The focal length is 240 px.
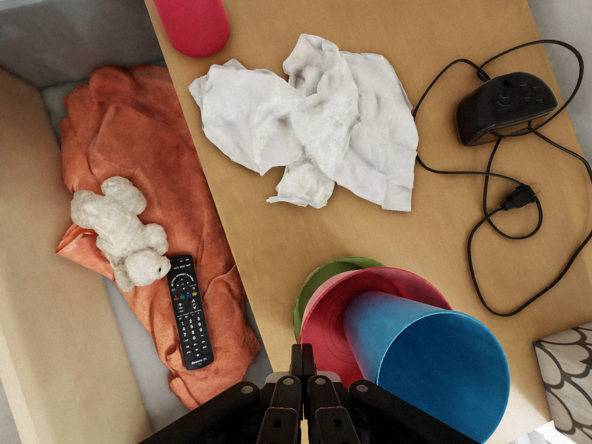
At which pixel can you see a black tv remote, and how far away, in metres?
(189,296), 0.441 metres

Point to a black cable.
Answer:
(522, 199)

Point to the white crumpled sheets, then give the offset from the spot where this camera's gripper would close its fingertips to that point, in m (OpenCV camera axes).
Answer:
(373, 116), offset (0.090, -0.217, 0.129)

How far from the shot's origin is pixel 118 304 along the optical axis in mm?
462

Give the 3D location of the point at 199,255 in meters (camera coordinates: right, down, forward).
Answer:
(-0.189, 0.066, 0.462)

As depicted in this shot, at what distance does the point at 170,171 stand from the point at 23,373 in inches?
13.52

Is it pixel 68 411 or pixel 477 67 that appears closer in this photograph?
pixel 477 67

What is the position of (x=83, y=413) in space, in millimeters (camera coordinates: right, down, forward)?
(-310, 279, 344)

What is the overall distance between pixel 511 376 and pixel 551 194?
241 millimetres

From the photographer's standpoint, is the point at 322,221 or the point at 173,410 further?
the point at 173,410

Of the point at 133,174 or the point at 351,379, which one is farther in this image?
the point at 133,174

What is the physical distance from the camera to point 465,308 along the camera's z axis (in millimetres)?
293

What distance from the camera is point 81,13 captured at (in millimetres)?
361

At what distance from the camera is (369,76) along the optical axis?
0.288 meters

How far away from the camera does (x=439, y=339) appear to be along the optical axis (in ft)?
0.551

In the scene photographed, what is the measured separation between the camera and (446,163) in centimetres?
30.0

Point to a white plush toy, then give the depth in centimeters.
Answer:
(118, 229), 36.7 centimeters

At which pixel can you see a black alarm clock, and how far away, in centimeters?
(503,108), 26.2 centimeters

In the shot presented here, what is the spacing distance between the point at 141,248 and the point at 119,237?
3.7cm

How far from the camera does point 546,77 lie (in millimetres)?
321

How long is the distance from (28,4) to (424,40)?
54.6 cm

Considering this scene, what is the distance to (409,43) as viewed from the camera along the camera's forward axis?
303 millimetres
